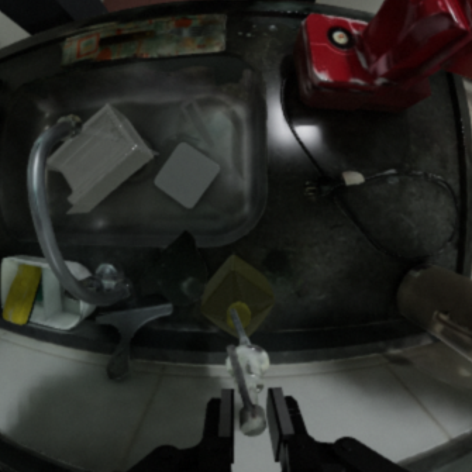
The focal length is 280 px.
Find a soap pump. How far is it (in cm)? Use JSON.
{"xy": [251, 381], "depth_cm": 13.7}
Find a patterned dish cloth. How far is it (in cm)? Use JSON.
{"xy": [88, 50], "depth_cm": 39.4}
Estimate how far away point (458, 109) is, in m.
0.375
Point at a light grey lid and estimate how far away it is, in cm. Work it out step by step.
Position in the image: (182, 172)
Edge pixels: (170, 197), (201, 153)
Size in pixels = sqrt((201 - 170)^2 + (197 - 153)^2) = 54 px
Physical size ≈ 10.7 cm
Depth = focal length * physical size / size in pixels = 280 * 10.7 / 54 = 55.5 cm
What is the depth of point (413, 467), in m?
0.129
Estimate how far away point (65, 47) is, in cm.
39.5
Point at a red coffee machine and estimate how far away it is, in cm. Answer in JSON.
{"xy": [336, 65], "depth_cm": 29.5}
